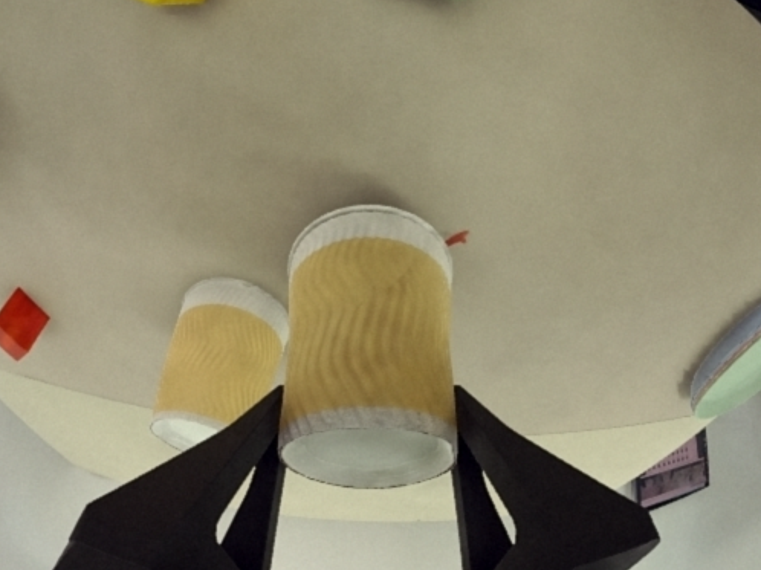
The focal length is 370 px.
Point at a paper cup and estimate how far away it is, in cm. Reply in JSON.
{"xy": [341, 384], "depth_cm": 8.8}
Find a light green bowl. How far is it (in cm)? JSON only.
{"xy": [718, 401], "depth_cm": 27.8}
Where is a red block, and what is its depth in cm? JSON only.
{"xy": [26, 314], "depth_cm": 20.4}
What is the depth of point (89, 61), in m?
0.106
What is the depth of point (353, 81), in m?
0.123
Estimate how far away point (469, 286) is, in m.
0.194
